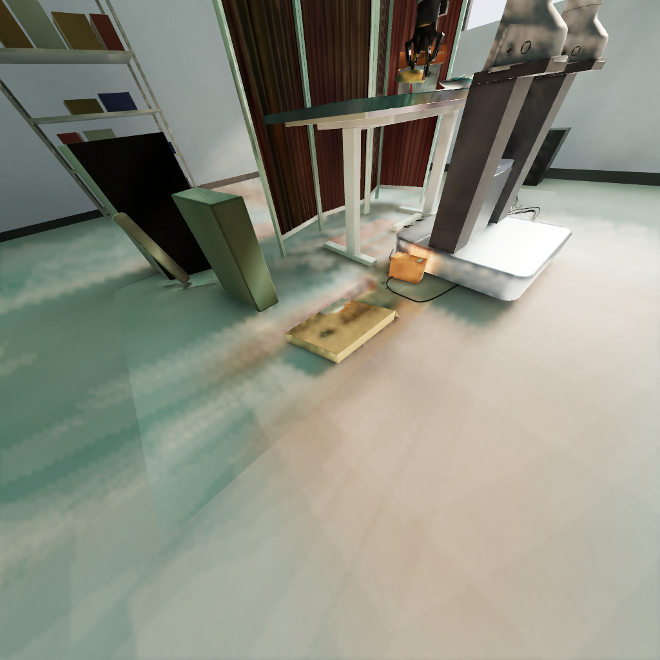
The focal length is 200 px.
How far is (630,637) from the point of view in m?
0.371

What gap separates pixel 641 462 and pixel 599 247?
53.85 inches

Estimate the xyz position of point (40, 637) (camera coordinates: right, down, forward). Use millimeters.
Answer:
(-612, 650, 431)

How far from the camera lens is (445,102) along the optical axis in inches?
35.07

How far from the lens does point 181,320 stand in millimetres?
1126

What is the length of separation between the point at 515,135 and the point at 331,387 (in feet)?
4.931

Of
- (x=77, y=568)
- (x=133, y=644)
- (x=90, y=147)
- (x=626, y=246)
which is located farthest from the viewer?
(x=626, y=246)

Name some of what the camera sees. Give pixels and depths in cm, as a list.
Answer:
- carton [355,320]: 91.4 cm
- orange box [400,269]: 115.9 cm

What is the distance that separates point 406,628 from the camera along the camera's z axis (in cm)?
39.8

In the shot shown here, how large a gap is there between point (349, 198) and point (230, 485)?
1390mm

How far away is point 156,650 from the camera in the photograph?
16.03 inches

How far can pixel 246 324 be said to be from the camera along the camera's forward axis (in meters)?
1.051

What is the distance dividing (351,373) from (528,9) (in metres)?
1.184

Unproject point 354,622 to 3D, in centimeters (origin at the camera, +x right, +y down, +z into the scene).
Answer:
(4.8, 58.6, 40.8)

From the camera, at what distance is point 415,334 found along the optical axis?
904 millimetres

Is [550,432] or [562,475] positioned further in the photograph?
[550,432]

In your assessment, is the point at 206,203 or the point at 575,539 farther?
the point at 206,203

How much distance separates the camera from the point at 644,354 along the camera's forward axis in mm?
742
